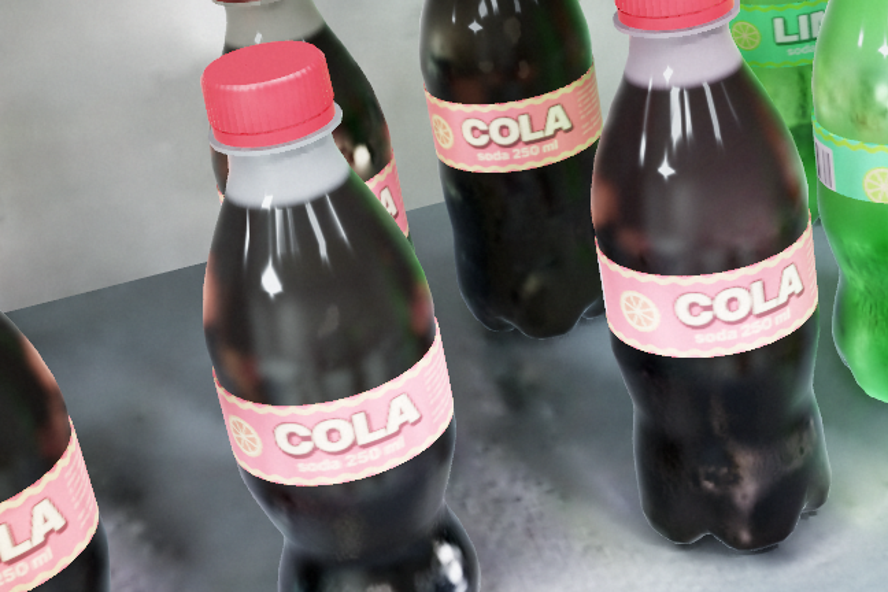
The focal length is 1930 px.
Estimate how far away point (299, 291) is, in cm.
45.1
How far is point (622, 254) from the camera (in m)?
0.496
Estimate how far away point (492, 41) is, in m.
0.601
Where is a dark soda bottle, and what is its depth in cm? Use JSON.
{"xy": [303, 388], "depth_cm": 45.8}
